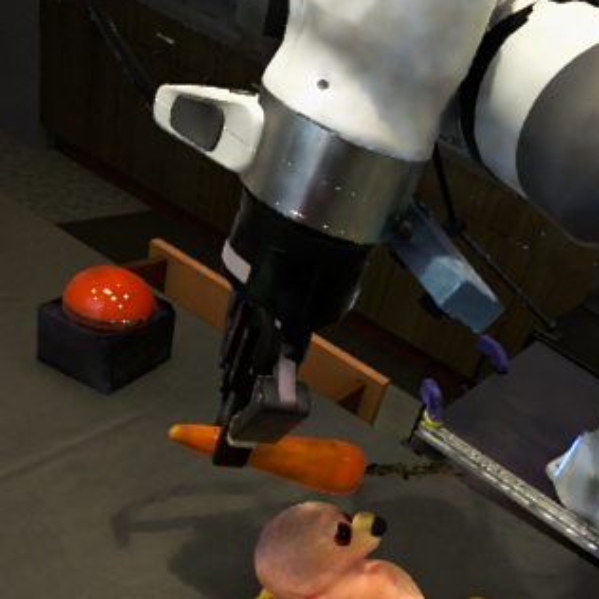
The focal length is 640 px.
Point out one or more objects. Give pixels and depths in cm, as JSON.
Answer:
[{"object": "orange carrot", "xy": [342, 471], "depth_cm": 44.5}]

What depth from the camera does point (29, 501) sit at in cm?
63.7

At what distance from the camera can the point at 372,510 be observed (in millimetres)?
690

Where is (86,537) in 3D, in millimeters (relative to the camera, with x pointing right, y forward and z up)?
(-180, 610, -216)

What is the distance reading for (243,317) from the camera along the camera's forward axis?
39.9 cm

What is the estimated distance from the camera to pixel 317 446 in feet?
1.475

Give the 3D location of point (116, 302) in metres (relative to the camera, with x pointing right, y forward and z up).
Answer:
(-0.183, 0.766, -0.011)

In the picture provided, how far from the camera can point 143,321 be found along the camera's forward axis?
0.785 meters

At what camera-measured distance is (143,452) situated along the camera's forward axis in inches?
28.12

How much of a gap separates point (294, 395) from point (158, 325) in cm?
48.2

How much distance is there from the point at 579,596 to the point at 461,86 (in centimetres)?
56.9

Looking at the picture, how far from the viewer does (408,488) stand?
0.731m

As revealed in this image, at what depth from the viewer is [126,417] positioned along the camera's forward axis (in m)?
0.756
